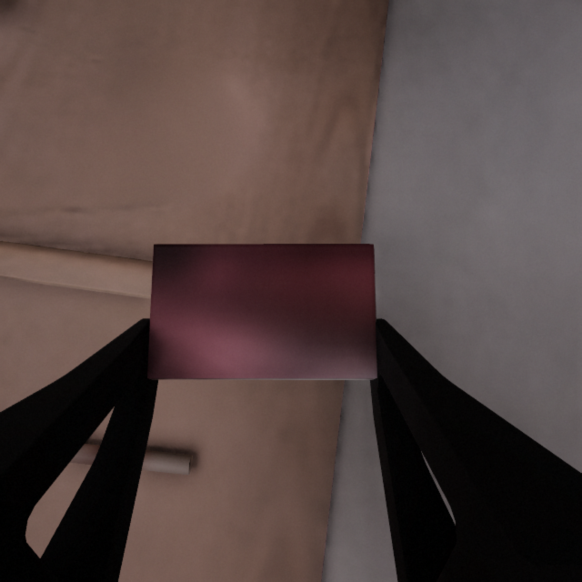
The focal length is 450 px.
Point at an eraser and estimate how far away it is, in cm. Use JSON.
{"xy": [296, 316], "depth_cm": 11.4}
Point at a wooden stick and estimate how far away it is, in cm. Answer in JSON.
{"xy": [181, 463], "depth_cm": 23.0}
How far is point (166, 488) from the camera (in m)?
0.24
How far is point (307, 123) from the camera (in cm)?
26.8
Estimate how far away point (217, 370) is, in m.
0.11
